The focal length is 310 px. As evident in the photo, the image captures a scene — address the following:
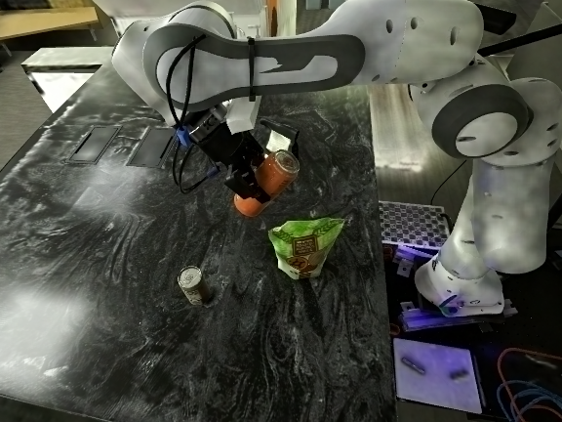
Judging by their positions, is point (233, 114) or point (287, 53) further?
point (233, 114)

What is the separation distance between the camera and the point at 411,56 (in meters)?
0.407

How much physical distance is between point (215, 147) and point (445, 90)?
347 millimetres

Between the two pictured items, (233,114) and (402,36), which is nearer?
(402,36)

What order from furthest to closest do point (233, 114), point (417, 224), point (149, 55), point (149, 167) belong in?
point (417, 224), point (149, 167), point (233, 114), point (149, 55)

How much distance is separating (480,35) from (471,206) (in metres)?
0.410

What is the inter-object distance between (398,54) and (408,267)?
0.791 meters

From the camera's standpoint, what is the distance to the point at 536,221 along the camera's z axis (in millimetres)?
605

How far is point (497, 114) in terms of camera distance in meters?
0.417

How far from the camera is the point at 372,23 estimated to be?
1.257 feet

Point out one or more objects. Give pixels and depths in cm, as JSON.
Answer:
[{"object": "table flap lid", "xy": [92, 148], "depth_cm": 112.5}, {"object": "orange can", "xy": [279, 175], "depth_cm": 56.4}, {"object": "small brown can", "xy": [191, 278], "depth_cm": 68.8}, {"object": "green packet", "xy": [312, 248], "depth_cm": 72.7}]

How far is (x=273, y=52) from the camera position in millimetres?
354

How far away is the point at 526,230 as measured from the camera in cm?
60.7

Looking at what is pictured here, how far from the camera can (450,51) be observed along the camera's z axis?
1.344 feet

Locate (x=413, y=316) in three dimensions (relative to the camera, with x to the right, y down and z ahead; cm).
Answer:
(36.5, 29.5, 93.1)

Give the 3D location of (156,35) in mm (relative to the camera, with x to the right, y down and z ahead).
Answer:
(-140, -195, 334)

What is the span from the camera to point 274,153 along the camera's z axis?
57.4cm

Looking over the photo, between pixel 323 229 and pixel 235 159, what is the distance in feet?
0.880
